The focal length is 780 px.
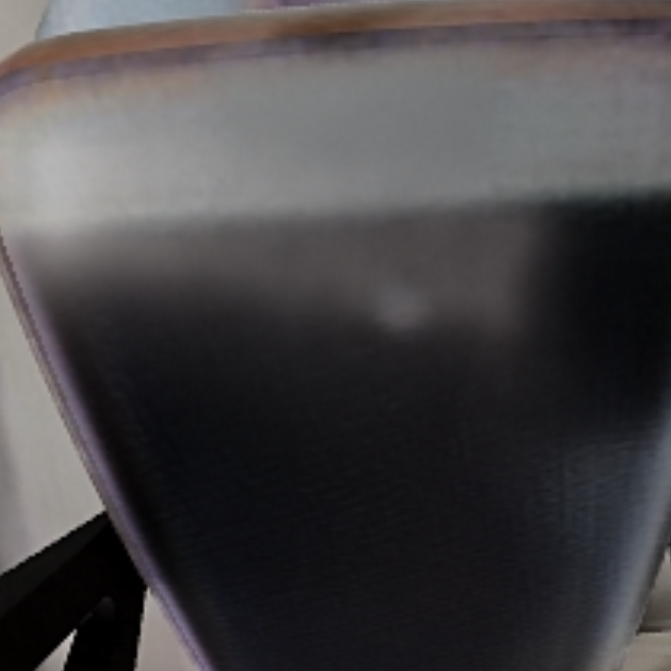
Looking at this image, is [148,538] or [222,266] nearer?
[222,266]

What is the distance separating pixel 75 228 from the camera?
0.075 metres

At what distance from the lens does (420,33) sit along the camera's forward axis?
0.060 m

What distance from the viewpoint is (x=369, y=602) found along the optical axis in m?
0.118

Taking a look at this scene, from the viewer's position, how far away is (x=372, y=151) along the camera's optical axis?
2.68 inches

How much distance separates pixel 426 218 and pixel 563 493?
0.155 feet

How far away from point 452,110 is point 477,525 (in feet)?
0.200

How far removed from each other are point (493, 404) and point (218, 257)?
0.036m

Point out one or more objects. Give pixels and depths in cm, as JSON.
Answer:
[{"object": "mobile phone", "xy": [333, 484], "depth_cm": 9.9}]

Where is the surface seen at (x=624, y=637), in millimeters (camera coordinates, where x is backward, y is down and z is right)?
(-128, 57, 51)

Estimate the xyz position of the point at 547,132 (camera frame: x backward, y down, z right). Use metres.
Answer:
(-0.066, -0.018, 0.019)

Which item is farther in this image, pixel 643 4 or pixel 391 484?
pixel 391 484

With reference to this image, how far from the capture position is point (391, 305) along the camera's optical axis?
0.260ft

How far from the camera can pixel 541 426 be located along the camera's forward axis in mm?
91

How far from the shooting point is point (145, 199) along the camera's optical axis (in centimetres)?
7.2

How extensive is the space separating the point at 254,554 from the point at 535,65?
0.078 metres

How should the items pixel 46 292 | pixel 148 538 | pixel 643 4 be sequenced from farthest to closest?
1. pixel 148 538
2. pixel 46 292
3. pixel 643 4

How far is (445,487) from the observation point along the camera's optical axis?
0.099 metres
